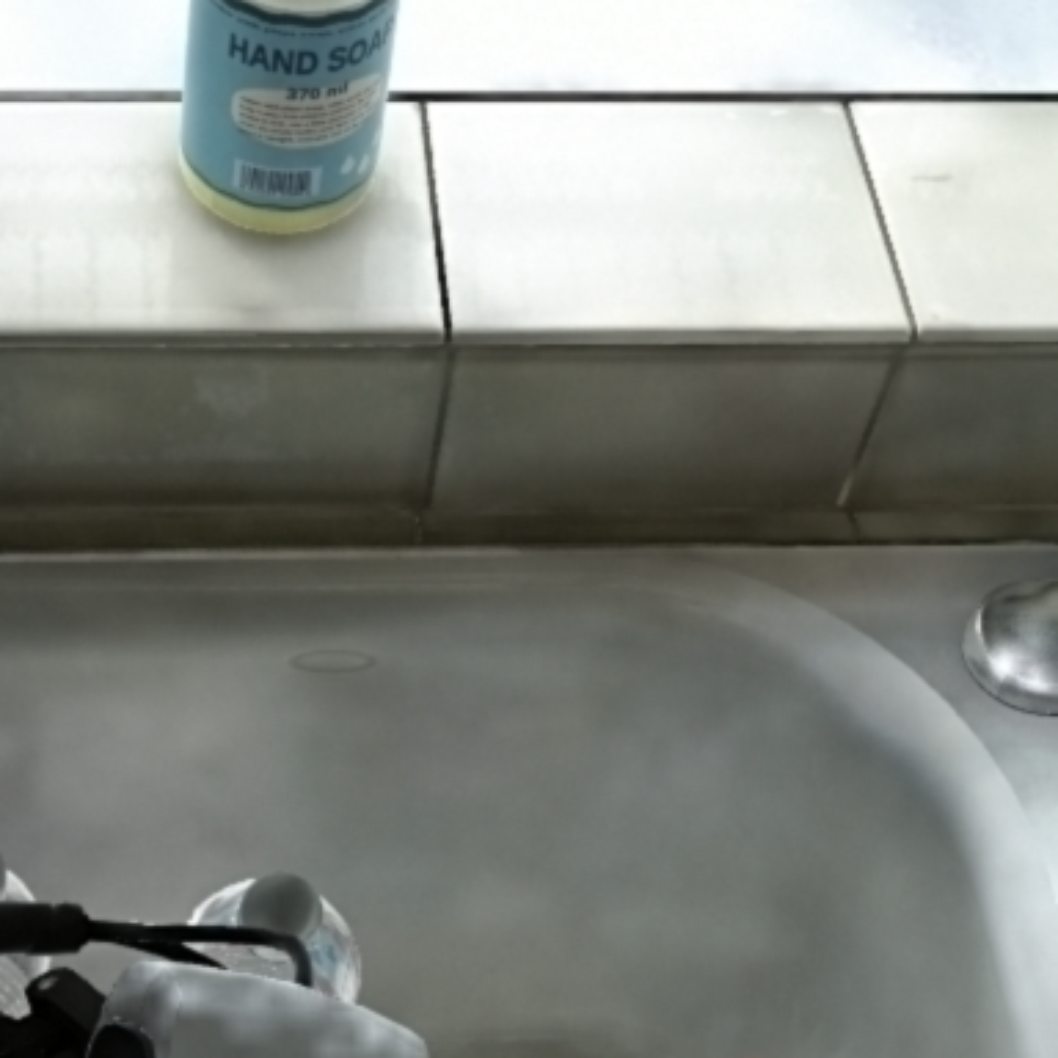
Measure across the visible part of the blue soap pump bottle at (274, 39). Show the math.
Real span ≈ 6.6 cm
Opposite edges: (187, 32), (393, 50)
Span in pixels = √((393 - 187)² + (50 - 32)²) = 207 px
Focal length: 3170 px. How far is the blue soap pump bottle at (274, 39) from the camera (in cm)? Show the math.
Distance = focal length · real span / span in pixels = 3170 · 6.6 / 207 = 101.1 cm
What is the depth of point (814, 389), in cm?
106.2
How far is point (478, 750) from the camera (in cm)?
112.6
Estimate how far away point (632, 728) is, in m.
1.12
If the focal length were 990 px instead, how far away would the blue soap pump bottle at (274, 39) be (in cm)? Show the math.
Distance = focal length · real span / span in pixels = 990 · 6.6 / 207 = 31.6 cm
